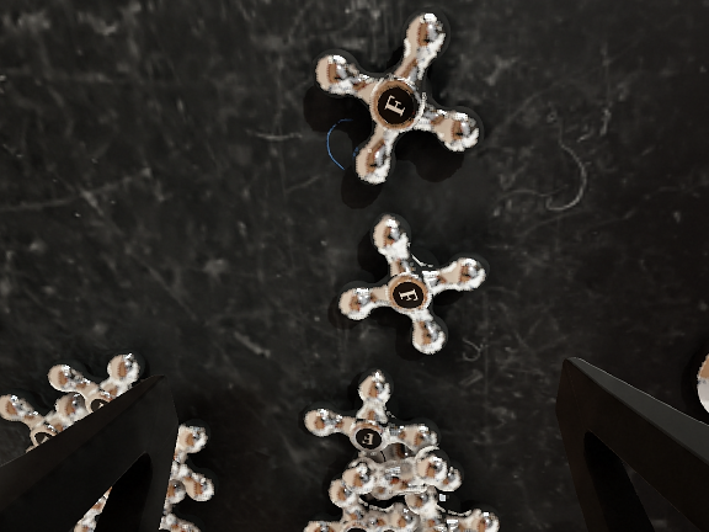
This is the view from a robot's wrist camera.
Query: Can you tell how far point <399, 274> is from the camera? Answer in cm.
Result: About 23.1 cm from the camera.
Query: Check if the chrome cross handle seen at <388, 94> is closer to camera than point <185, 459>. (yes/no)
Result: Yes
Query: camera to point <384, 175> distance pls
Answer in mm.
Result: Roughly 216 mm from the viewpoint.
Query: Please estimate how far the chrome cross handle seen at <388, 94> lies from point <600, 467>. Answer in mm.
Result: Best guess: 143 mm.
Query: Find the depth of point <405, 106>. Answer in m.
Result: I'd say 0.200 m.
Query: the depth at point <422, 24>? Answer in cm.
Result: Somewhere near 18.9 cm.
